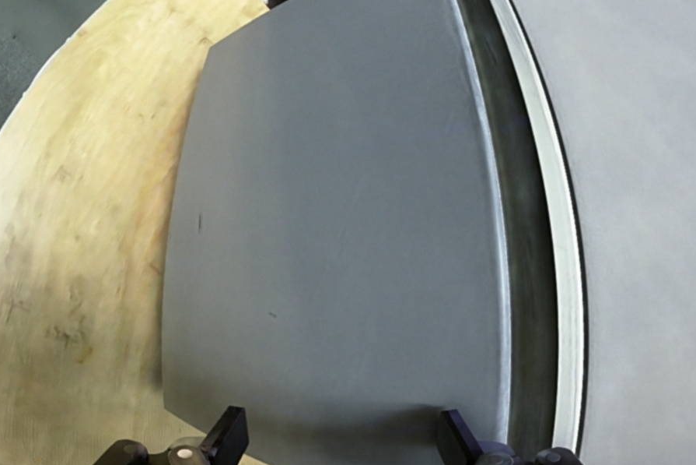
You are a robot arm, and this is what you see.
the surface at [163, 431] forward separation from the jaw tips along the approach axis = 12 cm
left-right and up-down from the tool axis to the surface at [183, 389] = 13 cm to the left, 4 cm down
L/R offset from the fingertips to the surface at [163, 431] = 19 cm to the left
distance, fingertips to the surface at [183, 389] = 16 cm
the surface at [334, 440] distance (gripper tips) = 3 cm
